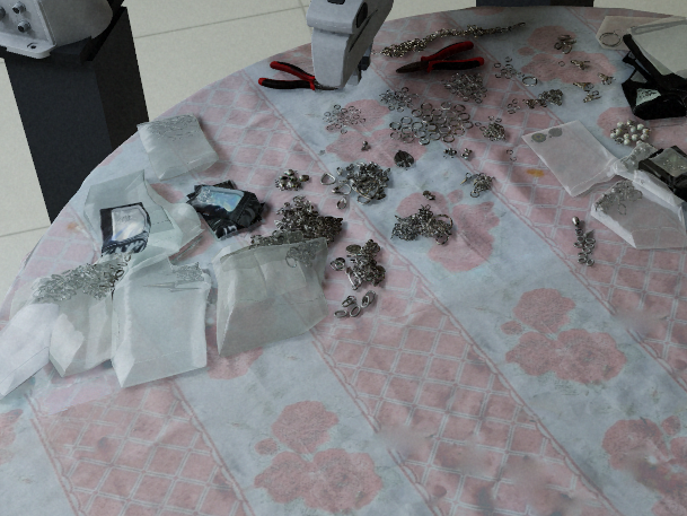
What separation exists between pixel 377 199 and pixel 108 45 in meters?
0.539

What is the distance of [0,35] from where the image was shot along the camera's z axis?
72.57 inches

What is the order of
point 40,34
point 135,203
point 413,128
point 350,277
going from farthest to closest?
point 40,34 → point 413,128 → point 135,203 → point 350,277

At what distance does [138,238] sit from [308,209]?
0.683 ft

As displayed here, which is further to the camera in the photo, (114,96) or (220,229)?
(114,96)

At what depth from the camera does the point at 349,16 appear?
61.46 inches

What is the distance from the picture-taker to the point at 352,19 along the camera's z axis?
5.112ft

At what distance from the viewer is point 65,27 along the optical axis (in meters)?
1.812

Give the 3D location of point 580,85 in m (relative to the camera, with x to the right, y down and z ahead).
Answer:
(0.317, -0.231, 1.723)

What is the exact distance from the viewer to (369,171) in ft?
5.279

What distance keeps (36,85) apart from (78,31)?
118 millimetres

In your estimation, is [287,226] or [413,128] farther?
[413,128]

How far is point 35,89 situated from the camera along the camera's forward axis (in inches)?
74.48

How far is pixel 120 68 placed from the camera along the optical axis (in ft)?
6.328

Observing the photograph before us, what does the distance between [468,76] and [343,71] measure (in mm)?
227

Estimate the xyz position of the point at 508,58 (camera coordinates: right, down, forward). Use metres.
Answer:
(0.227, -0.275, 1.778)

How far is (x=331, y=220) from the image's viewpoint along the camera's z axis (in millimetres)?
1539

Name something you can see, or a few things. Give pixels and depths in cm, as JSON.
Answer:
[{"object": "large cloudy bag", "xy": [270, 296], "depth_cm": 143.0}]
